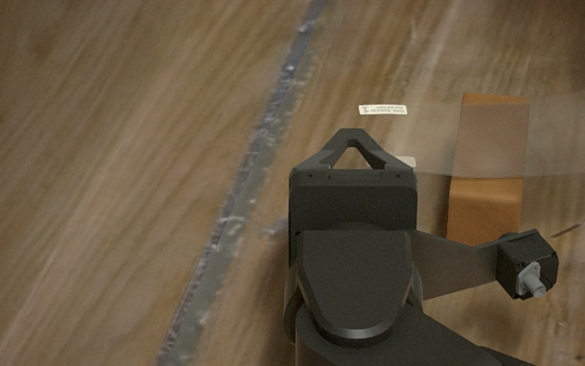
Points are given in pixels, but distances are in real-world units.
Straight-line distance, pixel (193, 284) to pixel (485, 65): 0.285 m.
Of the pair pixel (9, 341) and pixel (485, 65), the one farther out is pixel (485, 65).
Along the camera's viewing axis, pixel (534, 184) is 1.122 m out.
